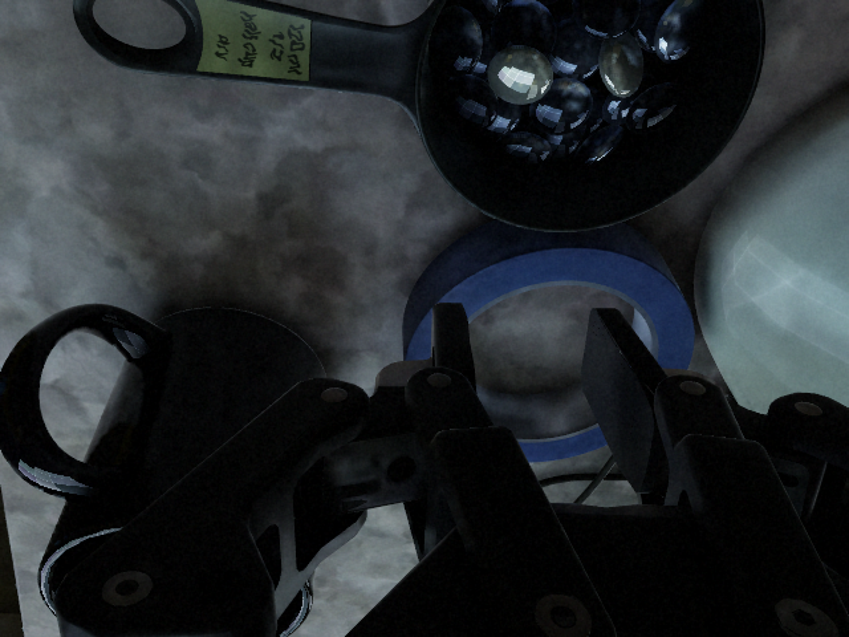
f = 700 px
- Distance, please: fingertips to the bead at (475,105). I need it in millimeters. Digits only.
= 68
- Figure out the three-component gripper-frame offset to the small rounded bead at (532,74). I need it in millimeters.
= right by 6 / up by 58 / forward by 40
- Determine if the spot at (45,20) is positioned left of the end effector. Return a boolean.
= true
